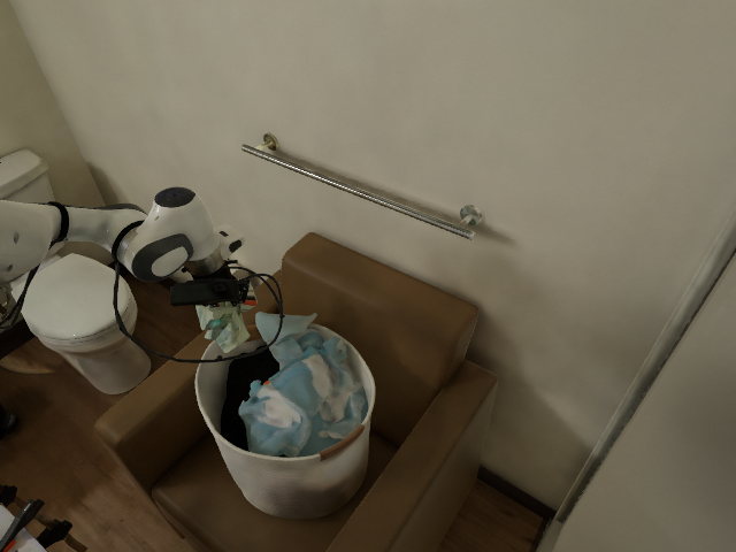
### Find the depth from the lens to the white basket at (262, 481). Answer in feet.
3.7 ft

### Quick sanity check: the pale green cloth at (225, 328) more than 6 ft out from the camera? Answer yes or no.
no

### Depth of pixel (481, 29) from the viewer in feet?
2.8 ft

